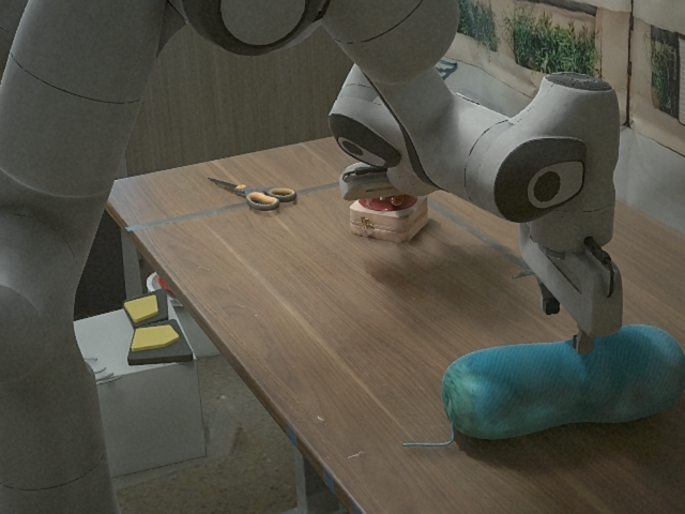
Check the photo: how much farther is the spot at pixel (131,202) than the spot at pixel (431,8) in m?
That's about 1.0 m.

Is the pink jewelry box at (376,227) farther from the camera than the spot at pixel (550,133), or is it the other way around?
The pink jewelry box at (376,227) sits farther back.

Is the spot at pixel (11,137) nearer the camera than the scissors at (274,198), or is it the reverse?
The spot at pixel (11,137) is closer.

